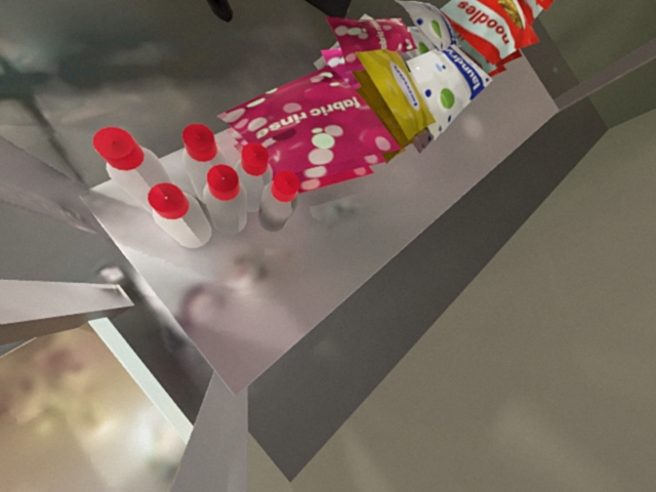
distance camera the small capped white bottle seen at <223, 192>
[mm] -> Somewhere near 250 millimetres.
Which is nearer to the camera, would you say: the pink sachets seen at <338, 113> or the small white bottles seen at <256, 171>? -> It's the small white bottles.
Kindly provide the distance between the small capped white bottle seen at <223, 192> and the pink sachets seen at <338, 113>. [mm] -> That's roughly 234 millimetres.
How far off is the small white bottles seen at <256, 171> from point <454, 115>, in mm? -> Around 397 millimetres.
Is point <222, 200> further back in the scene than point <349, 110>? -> No.
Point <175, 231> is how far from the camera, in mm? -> That's 276 millimetres.
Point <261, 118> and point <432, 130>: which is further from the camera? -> Point <432, 130> is deeper.
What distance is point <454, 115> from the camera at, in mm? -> About 470 millimetres.
